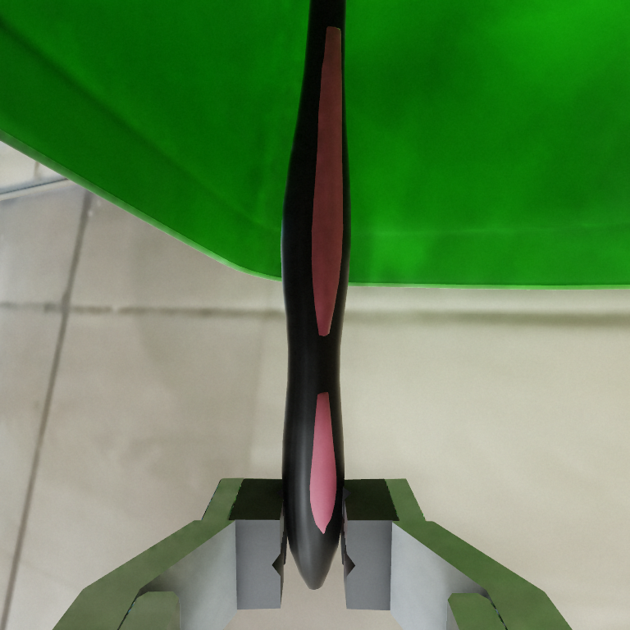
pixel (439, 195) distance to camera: 0.10 meters
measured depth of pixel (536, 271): 0.09 meters
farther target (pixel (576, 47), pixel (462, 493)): Pixel (462, 493)
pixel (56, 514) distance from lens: 0.19 meters
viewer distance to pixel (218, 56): 0.09 meters
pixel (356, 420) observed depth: 0.13 meters
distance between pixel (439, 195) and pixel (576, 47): 0.05 meters
